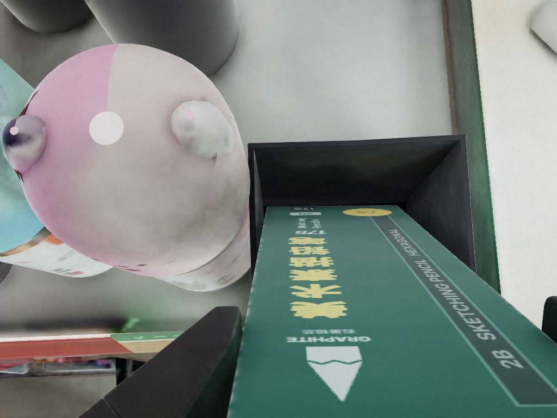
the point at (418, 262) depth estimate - 15.6 cm.
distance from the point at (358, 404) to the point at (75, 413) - 168.9 cm.
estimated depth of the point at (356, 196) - 29.9 cm.
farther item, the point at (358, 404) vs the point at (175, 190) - The point at (175, 190).
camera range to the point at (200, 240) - 17.6 cm.
